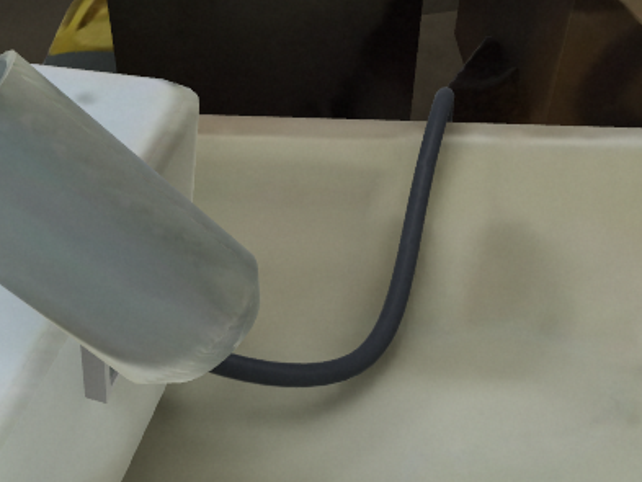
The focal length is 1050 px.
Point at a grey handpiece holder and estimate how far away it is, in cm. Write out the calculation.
Location: (116, 285)
Edge pixels: (24, 302), (144, 162)
Apparent size = sqrt((144 - 24)^2 + (302 - 162)^2) = 184 px
True size: about 3.0 cm
Depth = focal length * true size / apparent size = 1050 * 3.0 / 184 = 17.1 cm
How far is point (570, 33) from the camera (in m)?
1.02
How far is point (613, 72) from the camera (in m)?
1.07
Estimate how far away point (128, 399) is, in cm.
24.4
